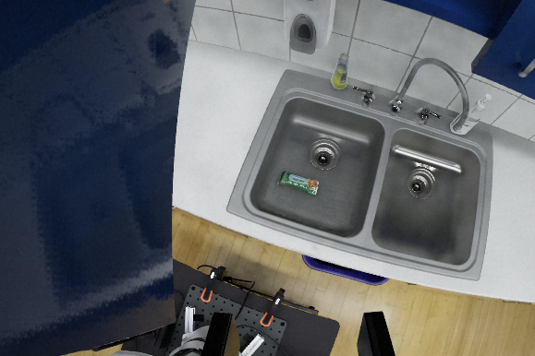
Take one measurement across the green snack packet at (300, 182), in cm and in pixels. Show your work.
Real size ≈ 13.0 cm
Endpoints: (280, 176), (317, 187)
Apparent size = √((317 − 280)² + (187 − 176)²) = 39 px
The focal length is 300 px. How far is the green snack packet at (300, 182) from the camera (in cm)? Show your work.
Distance from the camera = focal length × real size / apparent size = 300 × 13.0 / 39 = 100.0 cm
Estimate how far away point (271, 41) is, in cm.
101.8
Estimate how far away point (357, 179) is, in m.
1.03
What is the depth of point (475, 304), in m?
1.44
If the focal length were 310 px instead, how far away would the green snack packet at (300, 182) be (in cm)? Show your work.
Distance from the camera = focal length × real size / apparent size = 310 × 13.0 / 39 = 103.3 cm
